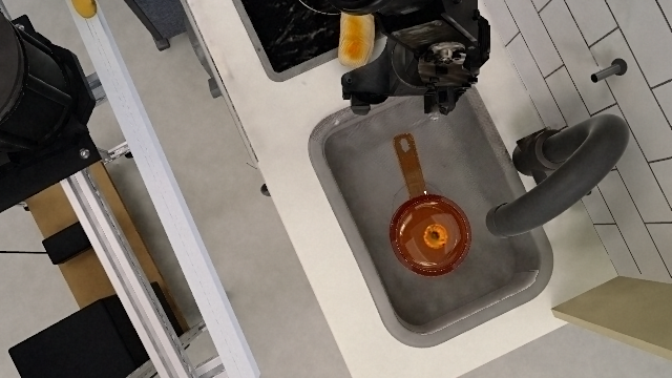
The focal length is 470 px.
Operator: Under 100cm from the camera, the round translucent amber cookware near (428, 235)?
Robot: Yep.
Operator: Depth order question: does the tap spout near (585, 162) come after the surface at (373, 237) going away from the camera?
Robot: Nope.
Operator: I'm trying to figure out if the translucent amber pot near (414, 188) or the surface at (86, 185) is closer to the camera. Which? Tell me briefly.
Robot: The closer one is the surface at (86, 185).
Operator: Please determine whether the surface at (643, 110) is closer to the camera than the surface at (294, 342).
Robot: Yep.
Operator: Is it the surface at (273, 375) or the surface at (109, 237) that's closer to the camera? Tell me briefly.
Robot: The surface at (109, 237).
